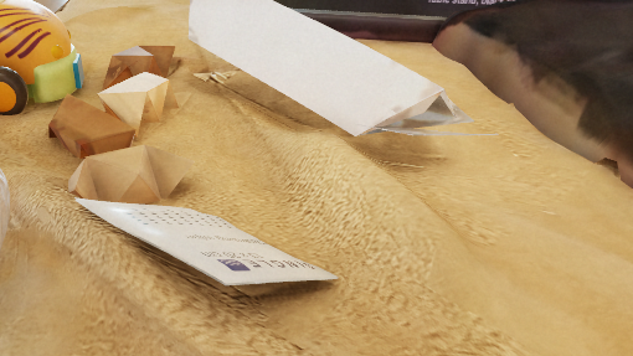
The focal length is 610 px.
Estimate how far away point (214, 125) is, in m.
0.36
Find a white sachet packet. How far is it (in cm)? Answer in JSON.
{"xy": [205, 247], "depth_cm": 20.7}
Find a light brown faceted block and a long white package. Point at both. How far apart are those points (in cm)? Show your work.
Light brown faceted block: pixel (125, 173), depth ≈ 25.9 cm
Long white package: pixel (268, 32), depth ≈ 33.7 cm
Offset in the image plane ≈ 10.6 cm
Depth offset = 33.7 − 25.9 = 7.8 cm
Straight-line distance = √(offset in the image plane² + depth offset²) = √(10.6² + 7.8²) = 13.2 cm
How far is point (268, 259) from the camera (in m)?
0.22
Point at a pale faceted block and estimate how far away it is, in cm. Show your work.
Location: (152, 91)
Edge pixels: (129, 78), (151, 122)
Size in the image = √((151 − 129)² + (122 − 78)²) = 49 px
Physical size ≈ 2.9 cm
Distance = focal length × physical size ÷ size in the image = 610 × 2.9 ÷ 49 = 36.1 cm
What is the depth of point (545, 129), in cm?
36.8
